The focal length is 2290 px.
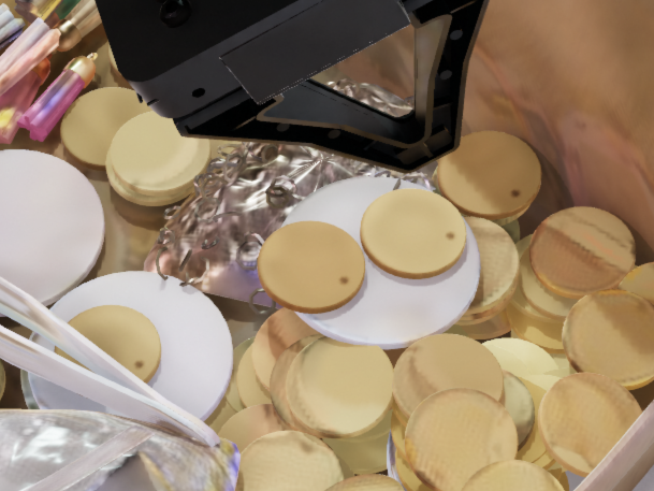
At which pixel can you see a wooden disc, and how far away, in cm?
(403, 250), 57.0 cm

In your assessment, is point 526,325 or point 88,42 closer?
point 526,325

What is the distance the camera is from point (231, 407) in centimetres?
56.7

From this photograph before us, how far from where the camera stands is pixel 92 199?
0.60 m

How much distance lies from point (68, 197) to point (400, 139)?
15.3 cm

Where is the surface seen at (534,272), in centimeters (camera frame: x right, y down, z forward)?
(5.2, 0.7, 57.7)

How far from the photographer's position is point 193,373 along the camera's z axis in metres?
0.57

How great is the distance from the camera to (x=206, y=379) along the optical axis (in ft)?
1.87

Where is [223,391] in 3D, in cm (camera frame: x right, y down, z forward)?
(-2.6, 3.6, 56.7)

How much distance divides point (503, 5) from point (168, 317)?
0.381 ft

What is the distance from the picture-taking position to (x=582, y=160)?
584mm

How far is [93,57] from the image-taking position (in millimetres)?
627

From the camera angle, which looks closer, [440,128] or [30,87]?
[440,128]

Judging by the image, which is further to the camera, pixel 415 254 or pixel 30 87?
pixel 30 87

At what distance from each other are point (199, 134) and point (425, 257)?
152 mm

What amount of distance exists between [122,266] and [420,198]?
8.0 centimetres

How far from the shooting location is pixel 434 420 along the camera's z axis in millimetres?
541

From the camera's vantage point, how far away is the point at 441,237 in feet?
1.88
